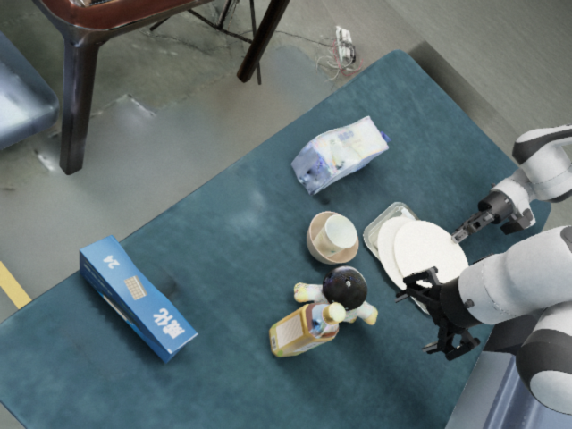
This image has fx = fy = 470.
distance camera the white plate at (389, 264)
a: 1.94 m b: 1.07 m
b

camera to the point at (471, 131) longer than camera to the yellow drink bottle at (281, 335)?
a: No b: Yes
b

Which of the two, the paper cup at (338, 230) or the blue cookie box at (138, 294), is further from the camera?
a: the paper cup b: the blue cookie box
a

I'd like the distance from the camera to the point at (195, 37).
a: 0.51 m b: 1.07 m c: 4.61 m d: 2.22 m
d

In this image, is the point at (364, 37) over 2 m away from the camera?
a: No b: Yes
b

